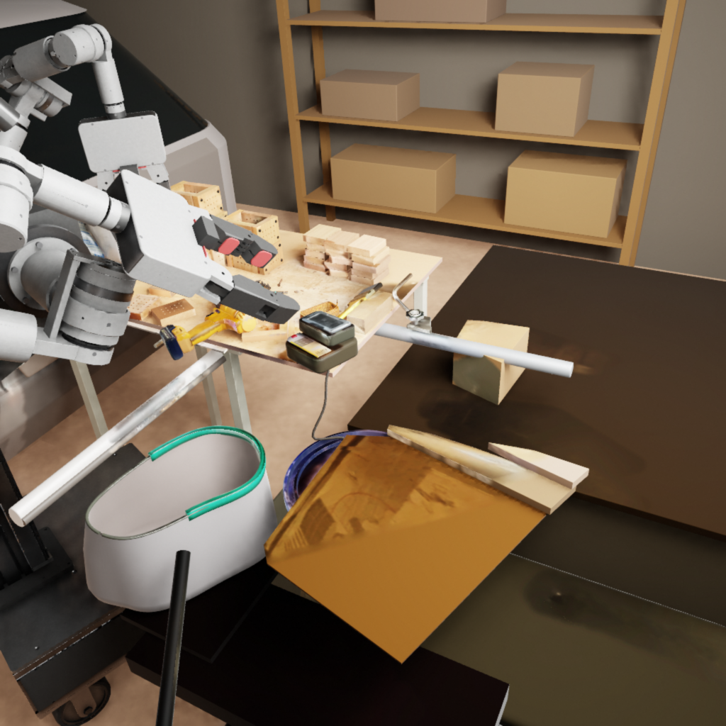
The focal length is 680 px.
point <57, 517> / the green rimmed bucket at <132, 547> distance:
0.65 metres
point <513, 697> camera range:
1.24 metres
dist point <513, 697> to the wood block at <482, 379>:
0.65 metres
